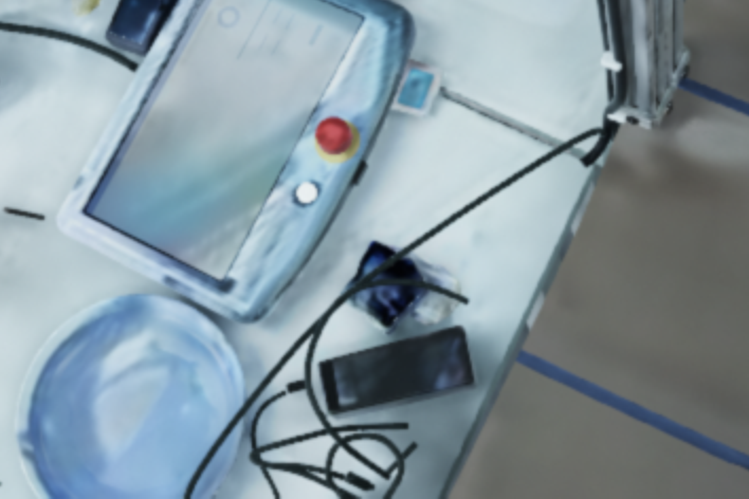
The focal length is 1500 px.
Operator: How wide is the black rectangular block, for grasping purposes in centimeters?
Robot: 5
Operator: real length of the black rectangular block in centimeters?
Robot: 12
